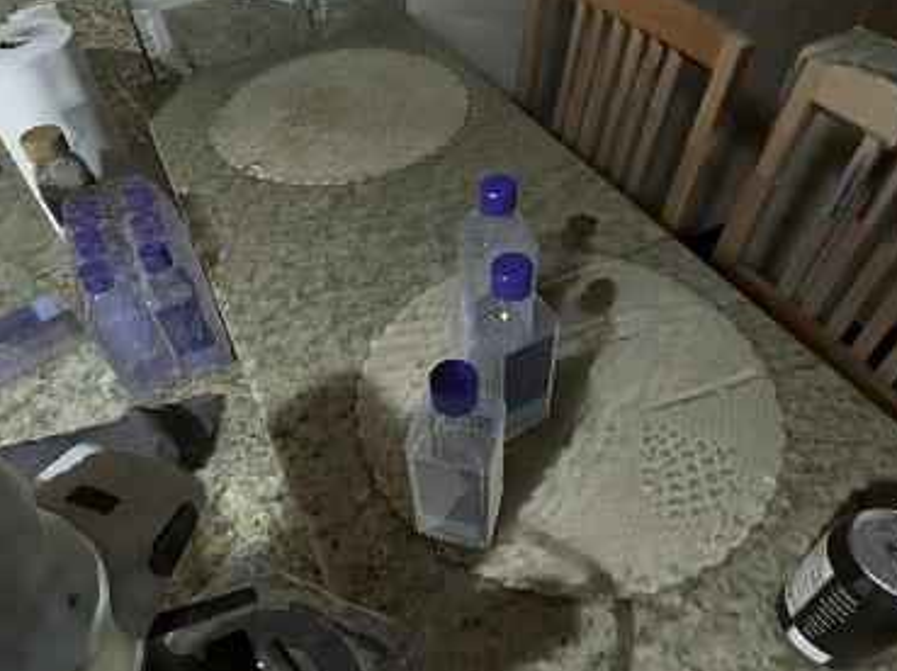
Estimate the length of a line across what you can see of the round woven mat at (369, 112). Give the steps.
Physical size ≈ 38.5 cm
Opposite edges: (209, 129), (468, 103)
Size in the image = √((468 - 209)² + (129 - 103)²) = 260 px
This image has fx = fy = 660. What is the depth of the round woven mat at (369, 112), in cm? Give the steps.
Depth = focal length · physical size / size in the image = 660 · 38.5 / 260 = 97.7 cm
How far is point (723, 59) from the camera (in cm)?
91.0
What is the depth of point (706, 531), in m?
0.520
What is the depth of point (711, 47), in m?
0.927
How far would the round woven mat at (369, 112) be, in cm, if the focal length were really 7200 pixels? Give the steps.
Depth = focal length · physical size / size in the image = 7200 · 38.5 / 260 = 1066.2 cm
